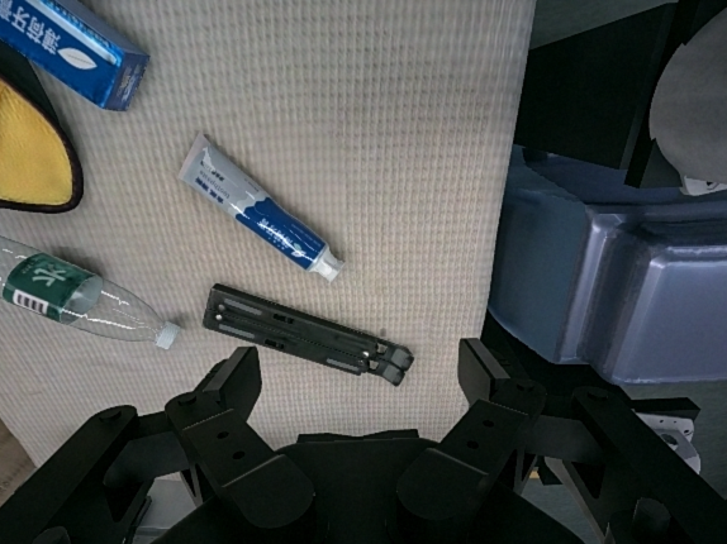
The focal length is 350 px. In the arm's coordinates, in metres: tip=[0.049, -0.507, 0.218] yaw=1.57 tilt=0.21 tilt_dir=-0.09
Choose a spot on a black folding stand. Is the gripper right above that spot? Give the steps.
Black folding stand: at (227, 320)
Going straight down, the gripper lands at: (362, 206)
Error right in the image ≈ -0.174 m
Error up in the image ≈ -0.133 m
Image right, in the arm's axes = (cos(yaw), sin(yaw)) = (cos(1.57), sin(1.57)) = (0.001, 1.000)
Image up, in the arm's axes = (-sin(yaw), cos(yaw)) = (-1.000, 0.001)
Move = error right × image right + error up × image up = -0.174 × (0.001, 1.000) + (-0.133) × (-1.000, 0.001) = (0.133, -0.174) m
New position = tip + move = (0.049, -0.507) + (0.133, -0.174) = (0.182, -0.681) m
Length of the move = √(0.133² + (-0.174)²) = 0.219 m
Lined up (within 0.02 m)? 0.219 ≥ 0.02, so no
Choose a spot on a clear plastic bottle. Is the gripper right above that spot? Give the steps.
Clear plastic bottle: at (3, 280)
Going straight down, the gripper lands at: (362, 206)
Error right in the image ≈ -0.371 m
Error up in the image ≈ -0.050 m
Image right, in the arm's axes = (cos(yaw), sin(yaw)) = (cos(1.57), sin(1.57)) = (0.001, 1.000)
Image up, in the arm's axes = (-sin(yaw), cos(yaw)) = (-1.000, 0.001)
Move = error right × image right + error up × image up = -0.371 × (0.001, 1.000) + (-0.050) × (-1.000, 0.001) = (0.050, -0.371) m
New position = tip + move = (0.049, -0.507) + (0.050, -0.371) = (0.099, -0.878) m
Length of the move = √(0.050² + (-0.371)²) = 0.374 m
Lined up (within 0.02 m)? 0.374 ≥ 0.02, so no
